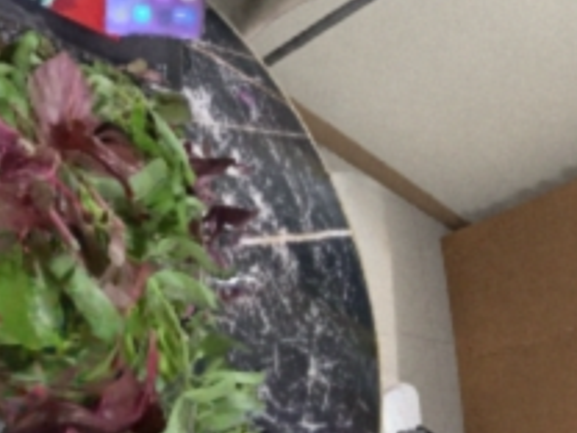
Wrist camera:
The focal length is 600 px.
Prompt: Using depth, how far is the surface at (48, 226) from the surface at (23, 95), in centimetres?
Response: 9.9

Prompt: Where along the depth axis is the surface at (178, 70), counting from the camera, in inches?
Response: 22.4

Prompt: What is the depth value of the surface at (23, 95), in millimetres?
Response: 373

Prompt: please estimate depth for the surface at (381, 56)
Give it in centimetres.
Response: 184.8

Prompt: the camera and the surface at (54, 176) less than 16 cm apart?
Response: No.

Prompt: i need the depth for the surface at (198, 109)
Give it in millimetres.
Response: 586

